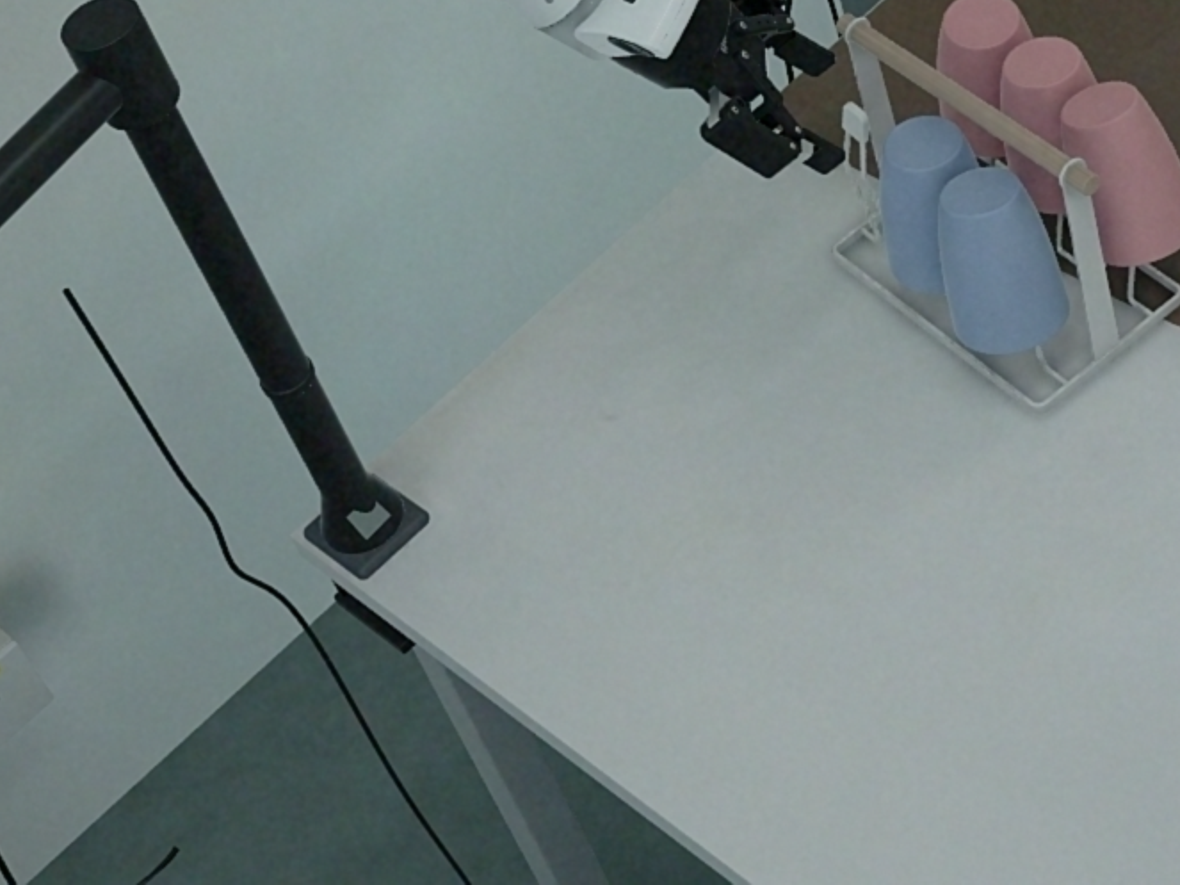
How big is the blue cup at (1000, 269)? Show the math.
Physical size ≈ 12.2 cm
Opposite edges: (975, 169), (1021, 352)
Size in the image = sqrt((1021 - 975)^2 + (352 - 169)^2) = 189 px
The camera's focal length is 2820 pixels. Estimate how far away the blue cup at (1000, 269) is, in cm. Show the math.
Depth = focal length * physical size / size in the image = 2820 * 12.2 / 189 = 182.0 cm
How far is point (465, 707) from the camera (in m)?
2.05
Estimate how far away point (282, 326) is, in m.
1.78
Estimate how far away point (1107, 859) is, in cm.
162.3
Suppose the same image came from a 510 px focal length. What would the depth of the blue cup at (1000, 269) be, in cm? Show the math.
Depth = focal length * physical size / size in the image = 510 * 12.2 / 189 = 32.9 cm
